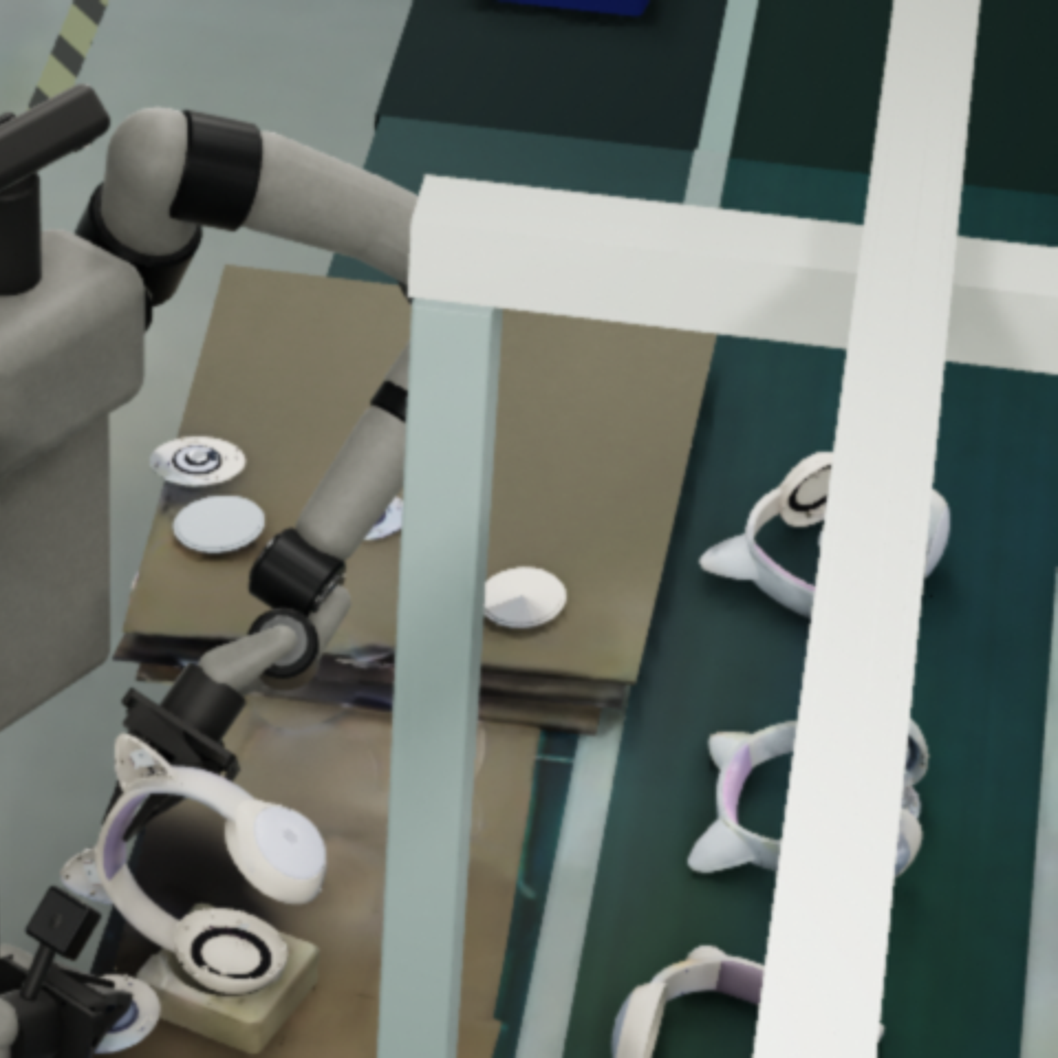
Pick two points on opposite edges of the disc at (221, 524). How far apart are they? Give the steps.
Actual span ≈ 8.1 cm
Endpoints: (174, 524), (263, 524)
Apparent span = 263 − 174 = 89 px
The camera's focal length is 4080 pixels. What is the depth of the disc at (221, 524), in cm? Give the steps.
Distance = focal length × actual span ÷ apparent span = 4080 × 8.1 ÷ 89 = 371.3 cm
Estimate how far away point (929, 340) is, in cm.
168.9
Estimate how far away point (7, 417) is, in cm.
315.4
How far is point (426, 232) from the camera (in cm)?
181.0
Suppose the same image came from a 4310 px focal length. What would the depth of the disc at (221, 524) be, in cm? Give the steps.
Distance = focal length × actual span ÷ apparent span = 4310 × 8.1 ÷ 89 = 392.3 cm
